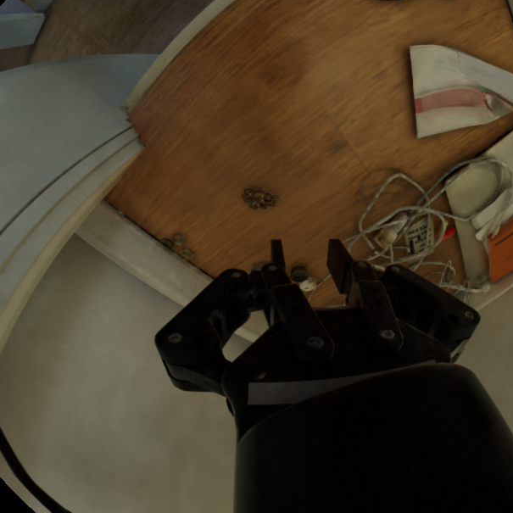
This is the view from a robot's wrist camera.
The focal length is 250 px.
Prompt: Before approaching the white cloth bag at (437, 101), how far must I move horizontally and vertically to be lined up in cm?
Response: Go 15.1 cm right and 13.3 cm up.

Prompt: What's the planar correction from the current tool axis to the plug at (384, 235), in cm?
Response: It's 12.3 cm right and 3.4 cm down.

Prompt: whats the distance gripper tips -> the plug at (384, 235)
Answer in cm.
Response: About 16.8 cm from the plug at (384, 235).

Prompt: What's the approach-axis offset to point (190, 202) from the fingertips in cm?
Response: Roughly 11.9 cm.

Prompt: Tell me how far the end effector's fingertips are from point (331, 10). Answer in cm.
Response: About 21.4 cm from point (331, 10).

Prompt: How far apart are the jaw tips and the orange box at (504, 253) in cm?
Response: About 40.6 cm straight-line.

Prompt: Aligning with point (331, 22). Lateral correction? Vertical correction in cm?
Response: Move 3.3 cm right and 19.1 cm up.

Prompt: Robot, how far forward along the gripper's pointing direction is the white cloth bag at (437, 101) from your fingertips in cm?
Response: 7.0 cm more.

